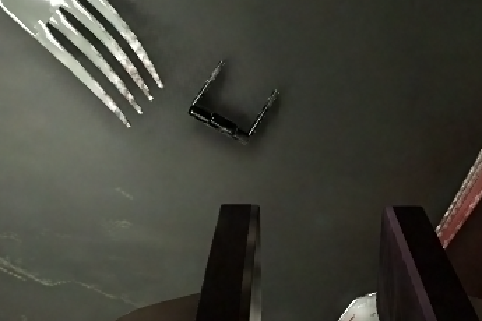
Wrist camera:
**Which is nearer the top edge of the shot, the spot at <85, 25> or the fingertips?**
the spot at <85, 25>

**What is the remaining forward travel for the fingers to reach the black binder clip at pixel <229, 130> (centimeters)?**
approx. 9.5 centimeters

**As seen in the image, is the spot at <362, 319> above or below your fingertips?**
below

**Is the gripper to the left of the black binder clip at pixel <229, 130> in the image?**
no

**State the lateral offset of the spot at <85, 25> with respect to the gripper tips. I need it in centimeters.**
left: 7.0 centimeters

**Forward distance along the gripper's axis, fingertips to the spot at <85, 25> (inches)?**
approx. 3.9 inches

